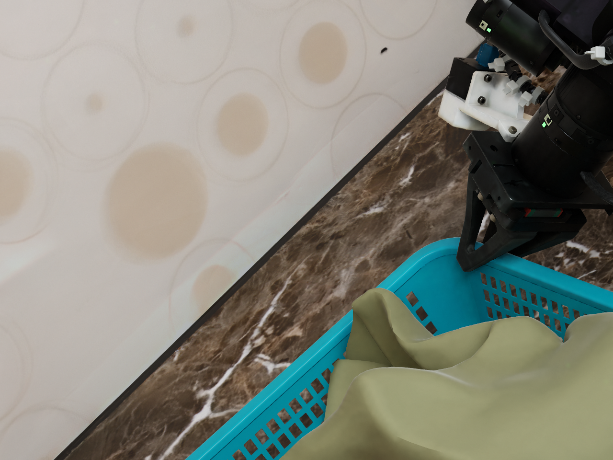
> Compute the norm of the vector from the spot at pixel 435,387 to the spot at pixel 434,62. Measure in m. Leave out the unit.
0.72
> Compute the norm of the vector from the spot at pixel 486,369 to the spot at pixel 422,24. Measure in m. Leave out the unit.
0.66
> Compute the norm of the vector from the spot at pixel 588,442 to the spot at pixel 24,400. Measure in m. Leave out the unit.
0.62
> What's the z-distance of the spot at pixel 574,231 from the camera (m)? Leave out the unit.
1.04
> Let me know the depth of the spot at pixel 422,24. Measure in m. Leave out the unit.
1.52
